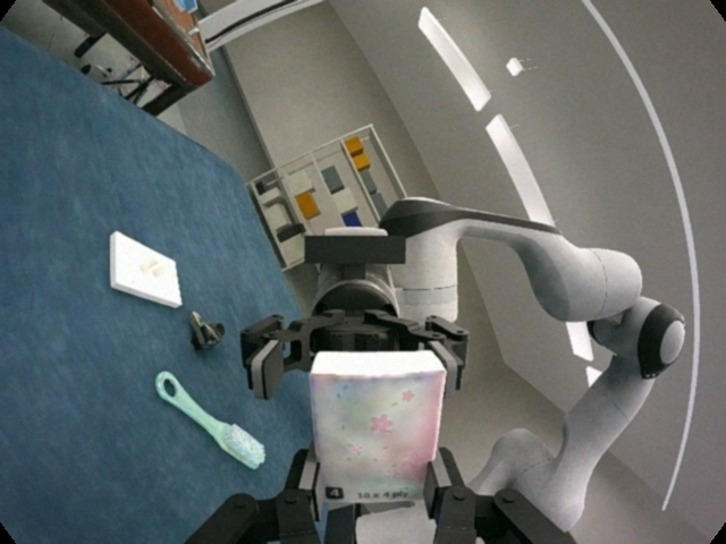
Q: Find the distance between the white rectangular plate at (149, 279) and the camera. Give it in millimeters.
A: Approximately 261 mm.
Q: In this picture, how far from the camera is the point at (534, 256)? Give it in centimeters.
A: I'd say 35.4 cm.
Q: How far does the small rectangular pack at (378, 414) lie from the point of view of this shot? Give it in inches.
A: It's 4.3 in away.
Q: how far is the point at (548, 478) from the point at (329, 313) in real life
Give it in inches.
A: Roughly 18.4 in in a straight line.
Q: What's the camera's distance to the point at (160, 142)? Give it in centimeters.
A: It's roughly 39.1 cm from the lens.
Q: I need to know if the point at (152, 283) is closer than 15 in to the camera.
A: yep
